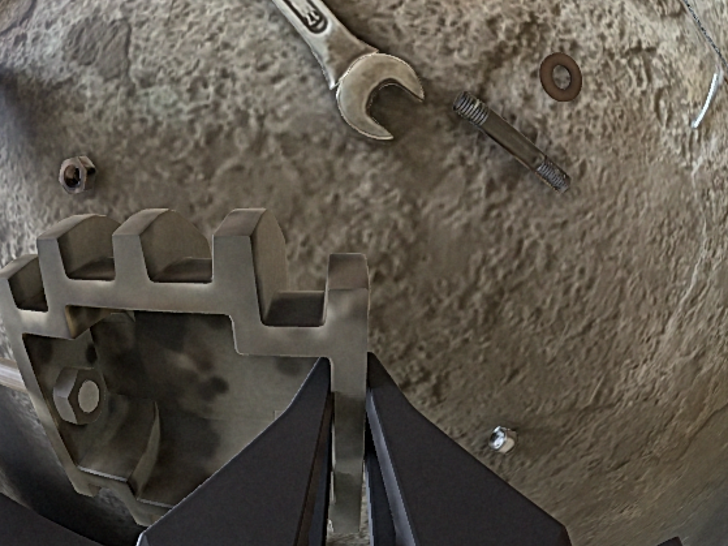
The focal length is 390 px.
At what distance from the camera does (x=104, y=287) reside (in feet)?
0.23

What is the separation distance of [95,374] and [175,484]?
4.4 centimetres

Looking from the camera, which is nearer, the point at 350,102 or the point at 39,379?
the point at 39,379

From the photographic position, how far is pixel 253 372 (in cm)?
11.5

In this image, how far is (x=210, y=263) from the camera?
8.2 centimetres

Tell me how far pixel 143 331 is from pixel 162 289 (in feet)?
0.16

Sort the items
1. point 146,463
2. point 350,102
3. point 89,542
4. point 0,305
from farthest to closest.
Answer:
point 89,542
point 350,102
point 146,463
point 0,305

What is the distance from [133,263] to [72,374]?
5.1cm

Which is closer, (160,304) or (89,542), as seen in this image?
(160,304)

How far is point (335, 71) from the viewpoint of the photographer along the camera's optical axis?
138 mm

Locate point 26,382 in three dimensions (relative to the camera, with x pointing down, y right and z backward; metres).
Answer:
(0.034, -0.095, -0.080)

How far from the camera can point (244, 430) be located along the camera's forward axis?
0.12 m

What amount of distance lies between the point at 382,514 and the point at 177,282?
70 mm

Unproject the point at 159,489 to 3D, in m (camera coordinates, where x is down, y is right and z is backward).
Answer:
(0.072, -0.064, -0.102)

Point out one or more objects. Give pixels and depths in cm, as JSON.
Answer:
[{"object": "brown washer", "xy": [577, 78], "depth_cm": 14.7}, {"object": "brownish hex nut", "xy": [72, 186], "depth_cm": 14.3}, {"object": "stud bolt", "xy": [541, 166], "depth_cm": 15.3}]

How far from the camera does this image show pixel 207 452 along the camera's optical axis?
117 millimetres

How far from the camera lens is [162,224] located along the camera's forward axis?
3.05 inches

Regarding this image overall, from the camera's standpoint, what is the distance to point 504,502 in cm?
4.4
